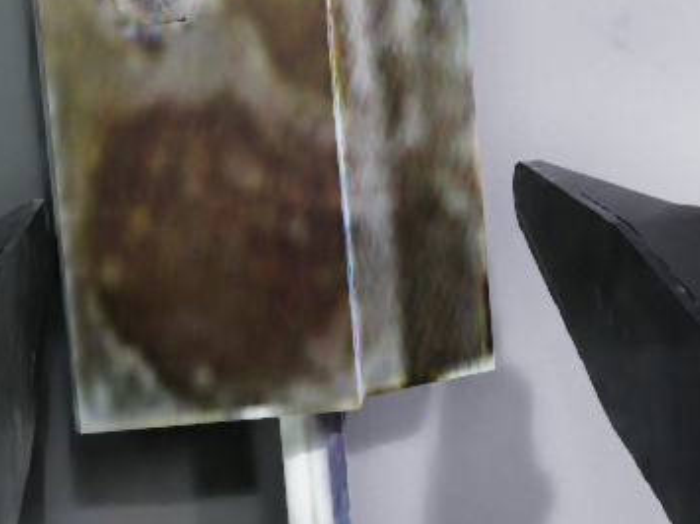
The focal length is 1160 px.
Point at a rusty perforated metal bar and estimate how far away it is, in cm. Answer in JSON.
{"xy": [202, 62], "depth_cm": 11.5}
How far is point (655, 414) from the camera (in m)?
0.098
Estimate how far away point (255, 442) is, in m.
0.158
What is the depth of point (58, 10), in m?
0.114
